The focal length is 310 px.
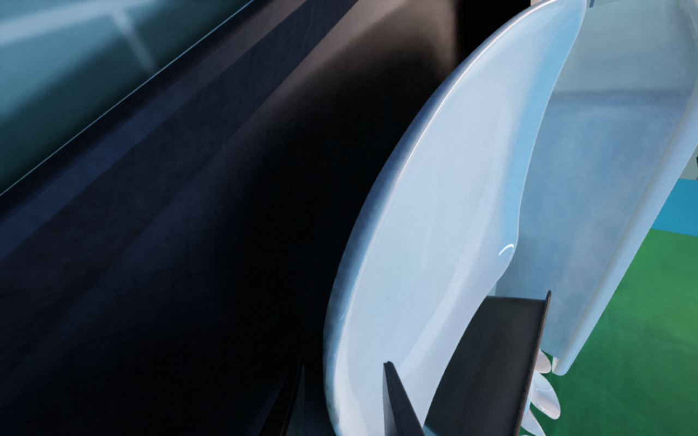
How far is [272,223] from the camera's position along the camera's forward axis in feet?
0.286

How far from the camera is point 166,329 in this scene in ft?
0.223

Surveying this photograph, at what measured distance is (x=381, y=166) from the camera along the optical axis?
133 millimetres

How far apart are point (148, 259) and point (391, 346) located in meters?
0.137

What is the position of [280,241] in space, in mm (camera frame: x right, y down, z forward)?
(-20, 7, 91)

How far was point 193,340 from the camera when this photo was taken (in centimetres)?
7.4

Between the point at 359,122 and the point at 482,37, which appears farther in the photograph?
the point at 482,37

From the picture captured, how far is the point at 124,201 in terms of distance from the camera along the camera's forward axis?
0.051 m

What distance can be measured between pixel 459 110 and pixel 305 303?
0.338 feet

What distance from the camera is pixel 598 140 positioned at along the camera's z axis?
288 millimetres

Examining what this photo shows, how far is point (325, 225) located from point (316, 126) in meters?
0.034

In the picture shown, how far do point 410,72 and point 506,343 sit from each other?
317 mm

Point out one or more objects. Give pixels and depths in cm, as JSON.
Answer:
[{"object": "white square plate", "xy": [465, 201], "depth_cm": 18.7}]

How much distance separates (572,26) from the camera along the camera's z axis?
6.76 inches

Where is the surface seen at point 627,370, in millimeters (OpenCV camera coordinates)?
(493, 270, 543)

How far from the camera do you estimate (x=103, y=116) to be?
42 millimetres

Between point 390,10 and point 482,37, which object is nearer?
point 390,10
